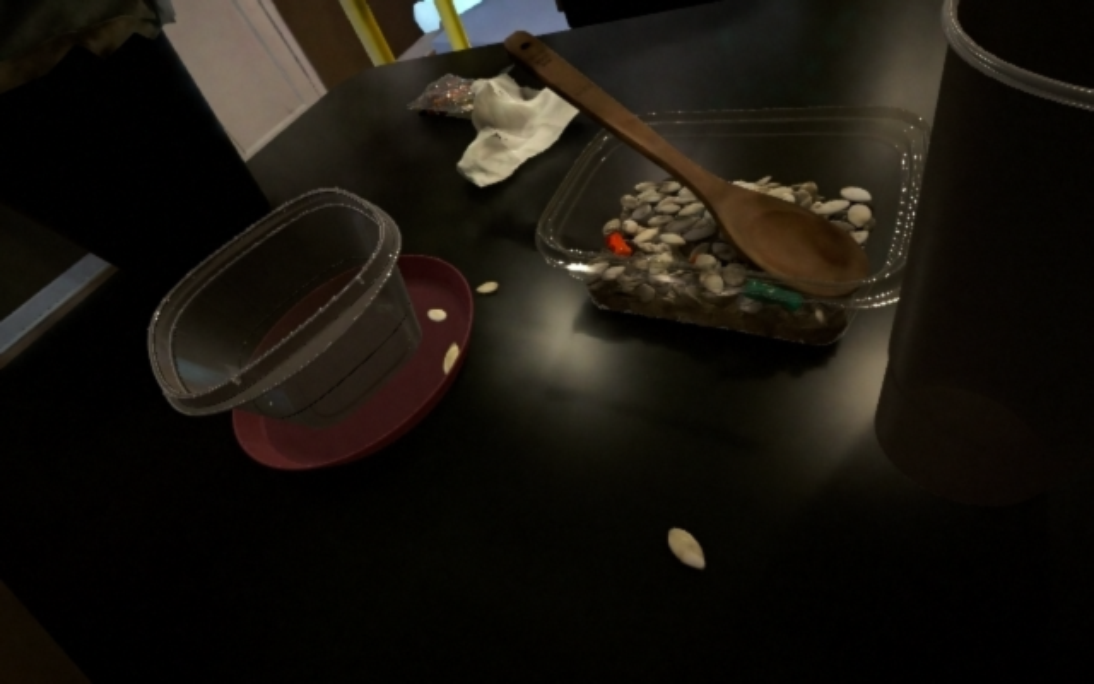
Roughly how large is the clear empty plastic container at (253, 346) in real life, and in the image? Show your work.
Real size ≈ 14.5 cm
Edges: (179, 410), (401, 244)
Size in the image = √((401 - 179)² + (410 - 244)²) = 277 px
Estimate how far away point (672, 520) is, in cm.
21.9
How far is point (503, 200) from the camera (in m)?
0.435
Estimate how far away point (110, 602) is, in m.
0.285
